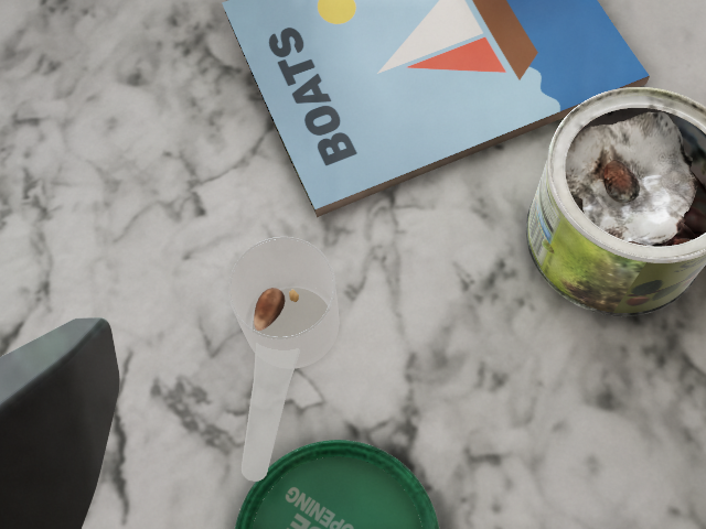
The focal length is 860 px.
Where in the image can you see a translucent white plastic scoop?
(317, 314)

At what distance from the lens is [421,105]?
0.447m

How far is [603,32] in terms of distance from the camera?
46.2cm

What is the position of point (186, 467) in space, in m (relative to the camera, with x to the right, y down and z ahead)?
(-0.074, 0.091, 0.381)

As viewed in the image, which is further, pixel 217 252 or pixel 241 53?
pixel 241 53

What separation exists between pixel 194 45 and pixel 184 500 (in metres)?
0.250

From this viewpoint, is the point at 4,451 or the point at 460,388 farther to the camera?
the point at 460,388

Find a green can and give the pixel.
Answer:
(627, 149)

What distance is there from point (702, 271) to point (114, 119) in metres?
0.311

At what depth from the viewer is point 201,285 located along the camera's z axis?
1.370 ft

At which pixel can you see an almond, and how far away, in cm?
(268,298), 40.3 cm

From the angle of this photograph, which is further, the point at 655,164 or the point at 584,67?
the point at 584,67

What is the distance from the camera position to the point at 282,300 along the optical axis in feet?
1.328

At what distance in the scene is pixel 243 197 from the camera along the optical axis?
0.437 m

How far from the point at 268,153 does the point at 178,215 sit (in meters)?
0.057

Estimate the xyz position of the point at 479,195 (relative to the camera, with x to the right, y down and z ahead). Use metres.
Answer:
(0.064, -0.035, 0.433)

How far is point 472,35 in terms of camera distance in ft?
1.517

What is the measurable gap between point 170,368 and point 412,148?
0.534 feet

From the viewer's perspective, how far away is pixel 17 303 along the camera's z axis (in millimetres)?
417

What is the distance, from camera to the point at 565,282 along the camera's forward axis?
398 mm
